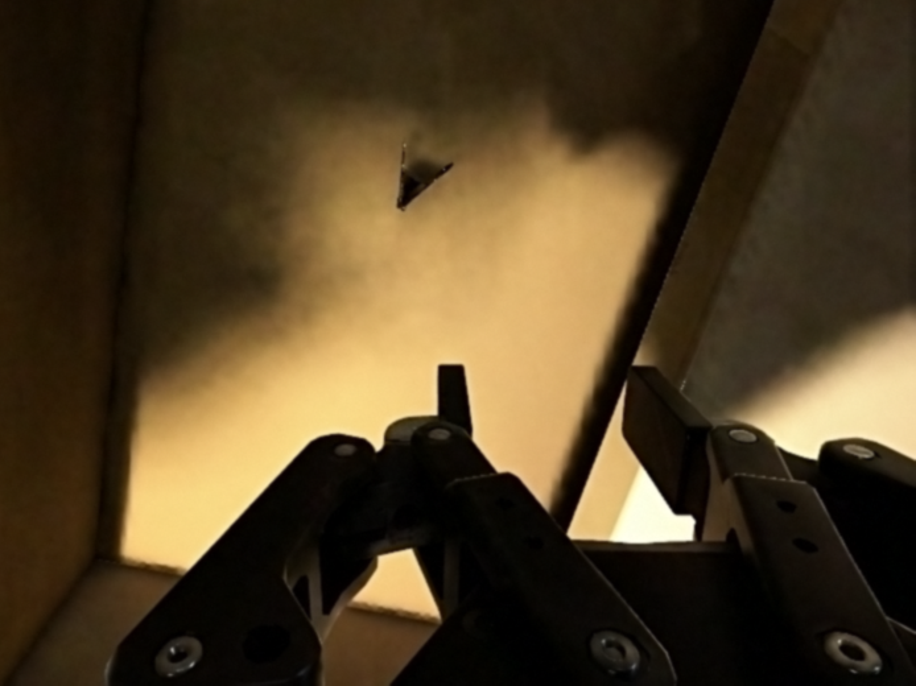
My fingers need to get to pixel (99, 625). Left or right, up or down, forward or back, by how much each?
26.1 centimeters to the left, 26.7 centimeters down, 17.9 centimeters forward

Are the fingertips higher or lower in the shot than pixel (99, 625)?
higher

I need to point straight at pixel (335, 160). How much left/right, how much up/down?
8.9 centimeters to the left, 5.2 centimeters up

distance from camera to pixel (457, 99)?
36.7 centimeters

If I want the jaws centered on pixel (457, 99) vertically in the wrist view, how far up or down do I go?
8.9 centimeters up

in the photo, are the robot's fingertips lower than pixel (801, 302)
yes

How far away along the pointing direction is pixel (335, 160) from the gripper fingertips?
23.7 centimeters

